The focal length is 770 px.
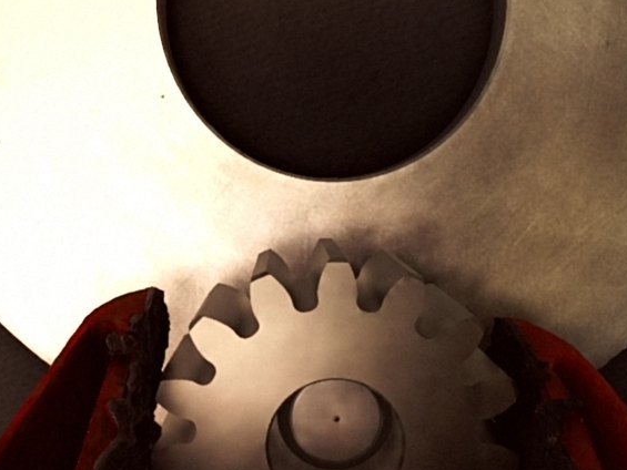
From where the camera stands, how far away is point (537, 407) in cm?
8.1

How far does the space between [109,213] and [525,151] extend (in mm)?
63

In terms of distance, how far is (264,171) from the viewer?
0.376 feet

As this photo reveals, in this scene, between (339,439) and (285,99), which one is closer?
(339,439)

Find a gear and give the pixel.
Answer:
[434, 376]

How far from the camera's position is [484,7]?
0.401 feet

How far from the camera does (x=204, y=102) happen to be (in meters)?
0.121

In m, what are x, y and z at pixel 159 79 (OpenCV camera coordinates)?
(-0.022, -0.023, 0.112)

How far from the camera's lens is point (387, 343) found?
85mm

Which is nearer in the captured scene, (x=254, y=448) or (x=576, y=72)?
(x=254, y=448)

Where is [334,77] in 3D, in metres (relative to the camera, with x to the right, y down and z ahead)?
(0.003, -0.025, 0.122)

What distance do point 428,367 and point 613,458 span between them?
0.91 inches

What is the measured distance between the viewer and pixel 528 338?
0.099 m

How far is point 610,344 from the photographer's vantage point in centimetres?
12.0

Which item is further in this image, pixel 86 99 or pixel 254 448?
pixel 86 99

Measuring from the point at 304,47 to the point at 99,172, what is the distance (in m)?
0.037

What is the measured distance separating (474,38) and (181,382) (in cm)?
7.3

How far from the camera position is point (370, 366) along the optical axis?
3.33 inches
